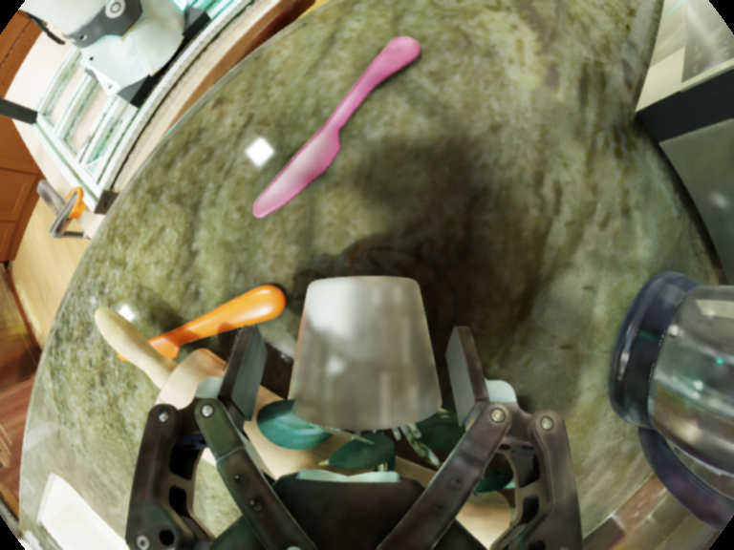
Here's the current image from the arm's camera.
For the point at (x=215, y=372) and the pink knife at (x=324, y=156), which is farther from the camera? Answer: The pink knife at (x=324, y=156).
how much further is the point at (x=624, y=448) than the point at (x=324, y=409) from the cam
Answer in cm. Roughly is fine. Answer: 8 cm.
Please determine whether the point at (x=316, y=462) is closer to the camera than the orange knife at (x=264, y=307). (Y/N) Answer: Y.
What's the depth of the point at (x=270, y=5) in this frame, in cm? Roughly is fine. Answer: 32 cm.
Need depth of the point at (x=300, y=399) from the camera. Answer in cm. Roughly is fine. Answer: 13 cm.
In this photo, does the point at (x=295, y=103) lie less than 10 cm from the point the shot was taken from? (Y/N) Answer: N.
